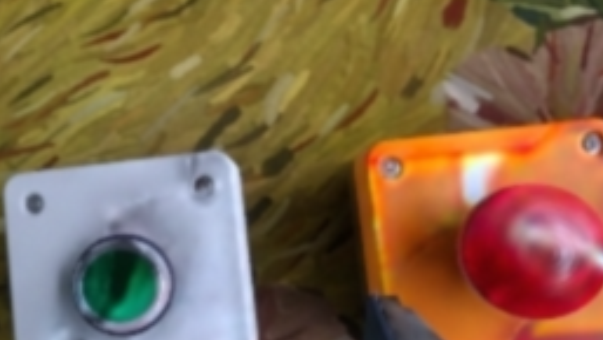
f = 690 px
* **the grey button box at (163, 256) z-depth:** 19.7cm
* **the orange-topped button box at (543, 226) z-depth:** 19.2cm
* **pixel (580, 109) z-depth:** 29.0cm
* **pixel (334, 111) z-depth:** 28.5cm
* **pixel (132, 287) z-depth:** 19.2cm
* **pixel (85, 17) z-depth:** 28.3cm
